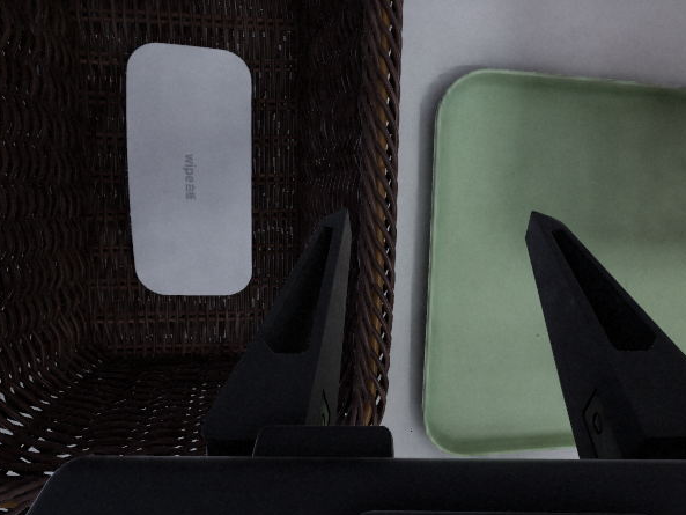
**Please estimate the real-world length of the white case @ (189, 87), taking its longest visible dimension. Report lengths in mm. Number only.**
129

